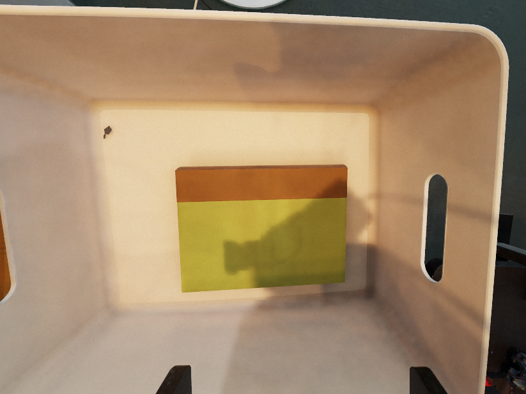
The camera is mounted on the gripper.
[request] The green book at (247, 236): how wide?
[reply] Around 19.6 cm.
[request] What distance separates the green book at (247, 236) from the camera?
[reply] Around 25.2 cm.
